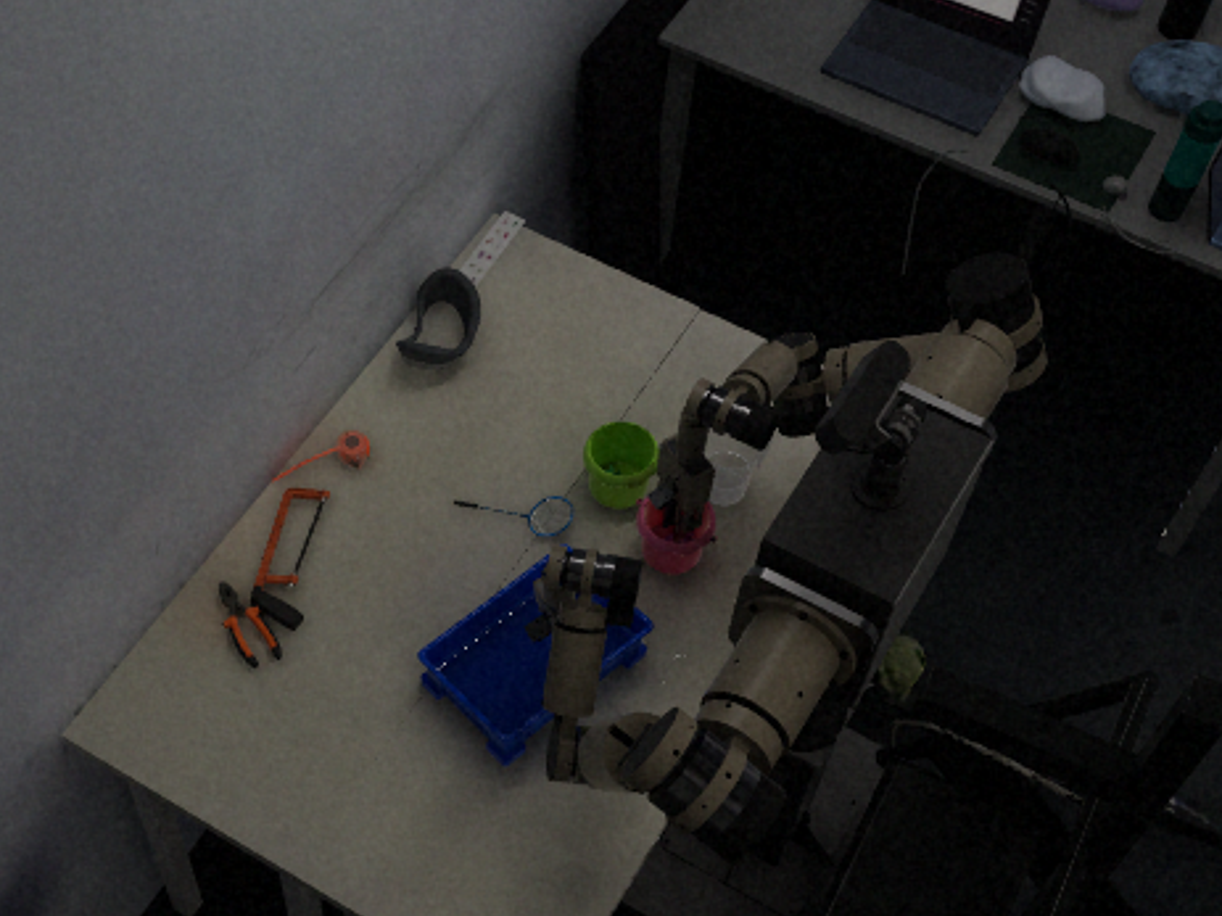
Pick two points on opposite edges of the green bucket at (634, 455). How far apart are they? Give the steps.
Physical size ≈ 13.6 cm
Opposite edges: (621, 422), (621, 509)
Size in the image = 509 − 422 = 87 px
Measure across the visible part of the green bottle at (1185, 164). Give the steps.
Physical size ≈ 23.3 cm
Opposite edges: (1158, 219), (1218, 100)
Size in the image = √((1218 − 1158)² + (219 − 100)²) = 133 px
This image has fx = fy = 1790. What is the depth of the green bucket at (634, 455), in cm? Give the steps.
Distance = focal length × physical size ÷ size in the image = 1790 × 13.6 ÷ 87 = 279.8 cm
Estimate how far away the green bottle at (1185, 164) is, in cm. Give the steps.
Distance = focal length × physical size ÷ size in the image = 1790 × 23.3 ÷ 133 = 313.6 cm
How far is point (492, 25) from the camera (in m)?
2.79
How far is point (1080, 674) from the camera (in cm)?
352.2
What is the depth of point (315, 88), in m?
2.40
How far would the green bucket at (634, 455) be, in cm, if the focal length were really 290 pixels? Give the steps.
Distance = focal length × physical size ÷ size in the image = 290 × 13.6 ÷ 87 = 45.3 cm
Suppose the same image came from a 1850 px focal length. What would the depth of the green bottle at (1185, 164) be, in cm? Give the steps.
Distance = focal length × physical size ÷ size in the image = 1850 × 23.3 ÷ 133 = 324.1 cm
